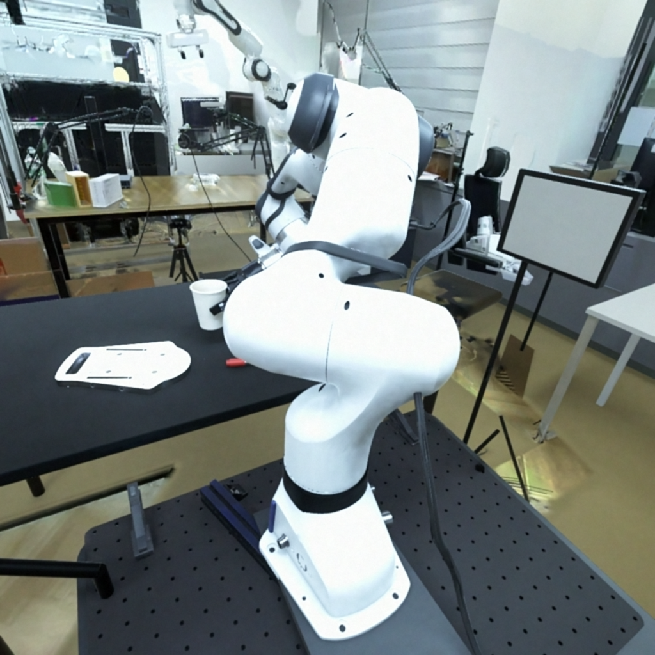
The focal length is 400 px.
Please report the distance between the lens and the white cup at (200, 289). Around 1026 millimeters.
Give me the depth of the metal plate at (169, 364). Maybe 948 millimeters.
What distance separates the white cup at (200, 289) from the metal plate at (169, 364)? Approximately 208 millimeters.
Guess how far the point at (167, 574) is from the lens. Its depth is about 556 millimeters.
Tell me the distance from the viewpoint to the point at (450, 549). Looks like 613 millimeters.
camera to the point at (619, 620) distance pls 541 millimeters, roughly.
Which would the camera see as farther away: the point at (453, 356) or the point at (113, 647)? The point at (113, 647) is the farther one.
